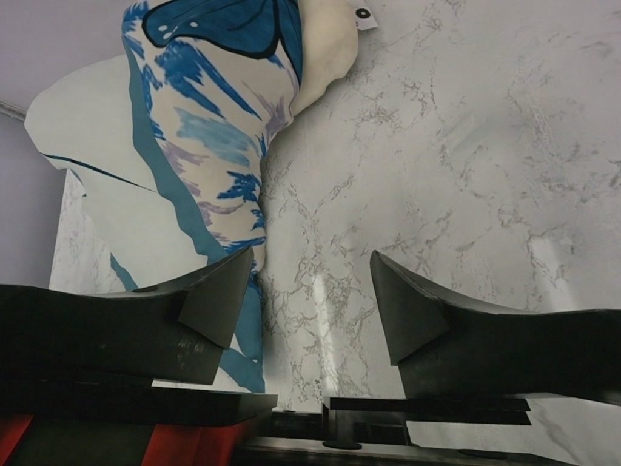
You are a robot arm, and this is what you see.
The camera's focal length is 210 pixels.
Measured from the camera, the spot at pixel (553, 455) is 158 mm away.
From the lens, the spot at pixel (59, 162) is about 313 mm away.
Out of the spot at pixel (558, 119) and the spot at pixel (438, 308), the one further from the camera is the spot at pixel (558, 119).
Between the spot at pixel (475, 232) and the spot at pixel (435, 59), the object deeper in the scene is the spot at pixel (435, 59).
